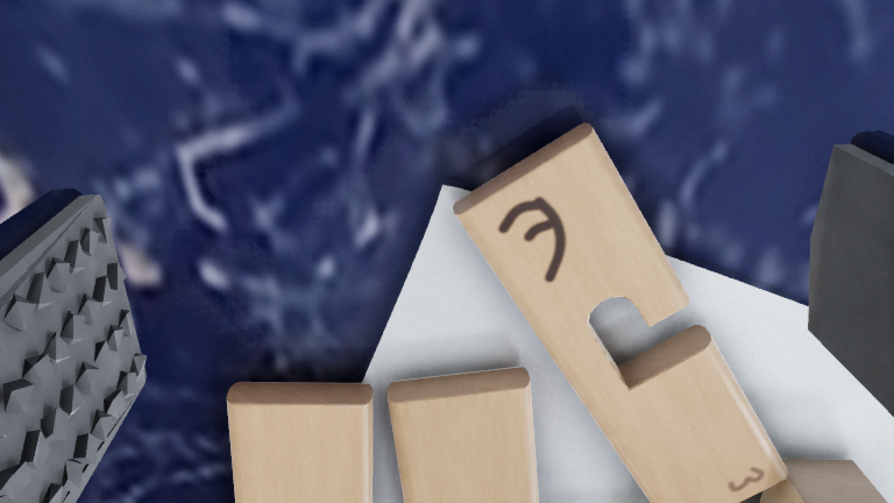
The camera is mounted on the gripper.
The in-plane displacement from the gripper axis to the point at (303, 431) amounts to 3 centimeters to the left and 6 centimeters down.
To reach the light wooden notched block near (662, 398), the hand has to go right.
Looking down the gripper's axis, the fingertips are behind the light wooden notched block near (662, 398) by 4 centimeters.
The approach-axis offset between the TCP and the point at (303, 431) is 4 centimeters.
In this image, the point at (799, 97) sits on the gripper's right.
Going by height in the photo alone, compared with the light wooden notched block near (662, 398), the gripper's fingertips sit higher.
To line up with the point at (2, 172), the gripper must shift left.
